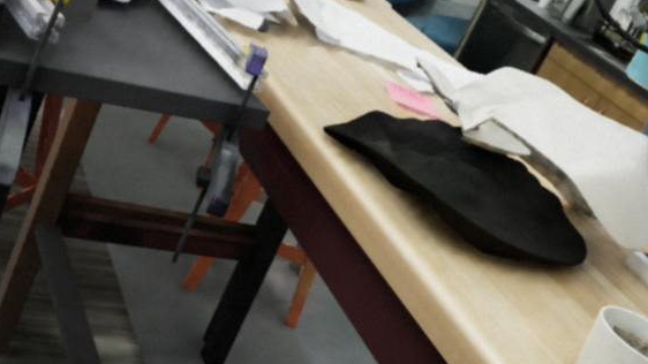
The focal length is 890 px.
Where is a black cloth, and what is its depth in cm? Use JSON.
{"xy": [436, 162], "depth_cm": 84.7}
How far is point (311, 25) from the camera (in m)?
1.45
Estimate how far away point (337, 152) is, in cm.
95.4
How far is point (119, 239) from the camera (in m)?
1.94
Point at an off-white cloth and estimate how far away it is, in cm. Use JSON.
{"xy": [550, 139], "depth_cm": 86.9}
